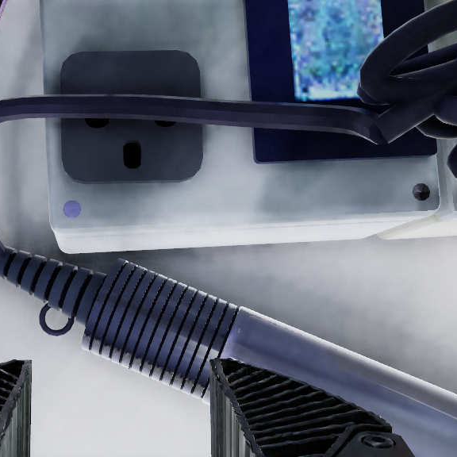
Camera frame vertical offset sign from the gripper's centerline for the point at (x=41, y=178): up
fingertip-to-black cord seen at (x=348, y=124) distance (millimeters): 85
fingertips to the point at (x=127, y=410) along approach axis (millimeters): 108
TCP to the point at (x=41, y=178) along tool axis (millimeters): 129
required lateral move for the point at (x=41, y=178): left
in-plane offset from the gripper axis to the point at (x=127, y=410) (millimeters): right 4 / down 39
